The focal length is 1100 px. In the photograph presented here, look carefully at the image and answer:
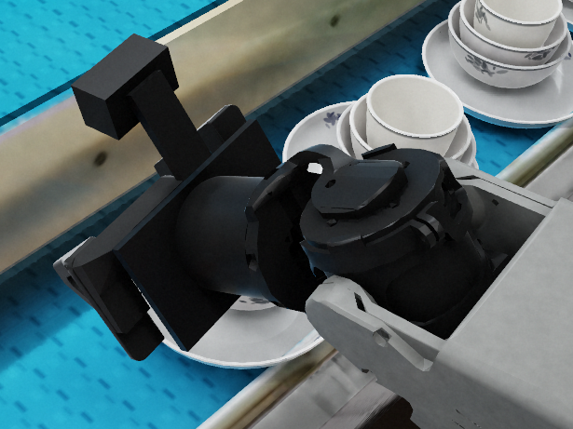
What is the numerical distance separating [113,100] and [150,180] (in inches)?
14.88

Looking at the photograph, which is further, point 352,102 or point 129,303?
point 352,102

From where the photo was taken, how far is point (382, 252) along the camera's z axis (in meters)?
0.413

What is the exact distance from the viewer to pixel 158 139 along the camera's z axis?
49.7 cm

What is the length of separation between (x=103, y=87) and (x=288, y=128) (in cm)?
44.2

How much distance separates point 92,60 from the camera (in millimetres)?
1006

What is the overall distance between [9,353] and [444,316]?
39.5 centimetres

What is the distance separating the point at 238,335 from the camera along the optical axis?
753mm

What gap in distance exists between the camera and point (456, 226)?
0.422 m

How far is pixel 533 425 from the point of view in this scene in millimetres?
382

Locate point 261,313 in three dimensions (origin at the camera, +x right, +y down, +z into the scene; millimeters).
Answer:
(-18, 69, 769)

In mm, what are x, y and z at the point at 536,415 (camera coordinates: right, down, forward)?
(85, 69, 377)

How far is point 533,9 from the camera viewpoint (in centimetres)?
97.5

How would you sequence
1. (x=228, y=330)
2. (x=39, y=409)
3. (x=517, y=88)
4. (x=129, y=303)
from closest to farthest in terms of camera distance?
(x=129, y=303) < (x=39, y=409) < (x=228, y=330) < (x=517, y=88)

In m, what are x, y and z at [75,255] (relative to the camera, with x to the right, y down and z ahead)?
(-0.100, 0.019, 0.521)

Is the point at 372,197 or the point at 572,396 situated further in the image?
the point at 372,197

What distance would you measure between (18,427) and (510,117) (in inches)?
19.36

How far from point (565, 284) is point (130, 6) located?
74.8 centimetres

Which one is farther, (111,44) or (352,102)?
(111,44)

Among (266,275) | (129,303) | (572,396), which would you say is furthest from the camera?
(129,303)

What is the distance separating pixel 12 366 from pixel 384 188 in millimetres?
394

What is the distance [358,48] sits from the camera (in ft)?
3.296

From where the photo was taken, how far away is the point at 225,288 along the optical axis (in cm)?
51.7
